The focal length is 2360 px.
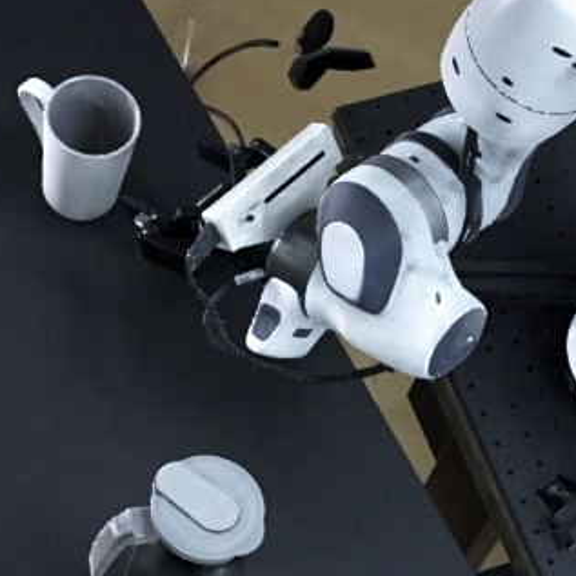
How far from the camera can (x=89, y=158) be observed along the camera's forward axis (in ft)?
6.759

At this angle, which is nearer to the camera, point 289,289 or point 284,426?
point 289,289

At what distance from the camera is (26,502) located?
2036mm

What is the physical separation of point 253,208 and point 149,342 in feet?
0.900

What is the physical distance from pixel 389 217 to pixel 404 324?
0.313 ft

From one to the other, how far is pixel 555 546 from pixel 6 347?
0.521 meters

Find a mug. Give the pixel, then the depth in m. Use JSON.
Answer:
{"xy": [88, 166], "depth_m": 2.073}

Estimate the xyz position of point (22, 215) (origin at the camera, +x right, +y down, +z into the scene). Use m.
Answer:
(-0.242, -0.066, 2.166)

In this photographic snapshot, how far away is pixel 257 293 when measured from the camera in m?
2.169

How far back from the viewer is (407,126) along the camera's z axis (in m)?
2.279

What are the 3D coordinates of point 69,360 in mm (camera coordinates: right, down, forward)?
(-194, 65, 2106)

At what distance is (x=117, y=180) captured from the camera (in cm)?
212.4

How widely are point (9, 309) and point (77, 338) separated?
0.066 metres

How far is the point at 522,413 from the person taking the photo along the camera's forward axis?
215.9cm

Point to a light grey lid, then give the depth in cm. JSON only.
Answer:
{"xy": [193, 491], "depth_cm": 180.6}

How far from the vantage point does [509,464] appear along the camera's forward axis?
2133mm

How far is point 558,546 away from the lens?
2.105m
